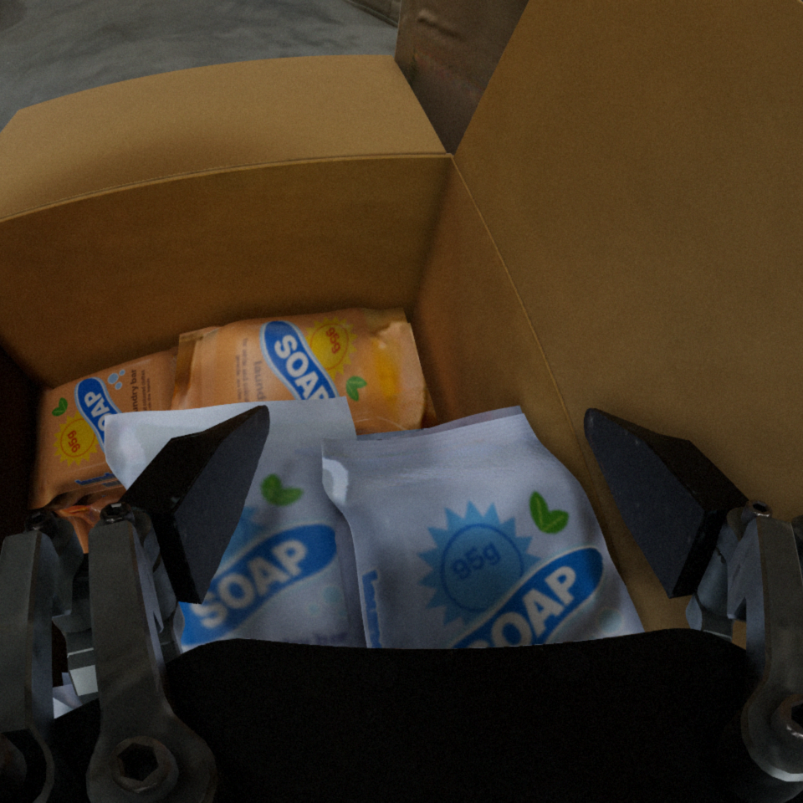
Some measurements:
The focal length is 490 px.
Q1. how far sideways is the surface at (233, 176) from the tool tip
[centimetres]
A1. Left: 7.6 centimetres

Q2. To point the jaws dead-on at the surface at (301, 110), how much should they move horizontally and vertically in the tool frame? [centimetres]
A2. Left: 5.6 centimetres, up: 10.4 centimetres

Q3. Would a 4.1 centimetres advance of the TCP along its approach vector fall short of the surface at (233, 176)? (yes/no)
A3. Yes

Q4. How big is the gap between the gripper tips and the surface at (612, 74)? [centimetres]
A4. 10.9 centimetres

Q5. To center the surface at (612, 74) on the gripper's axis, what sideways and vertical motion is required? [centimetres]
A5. Right: 5.1 centimetres, up: 9.6 centimetres

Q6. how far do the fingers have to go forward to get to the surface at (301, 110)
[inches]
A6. 4.6 inches

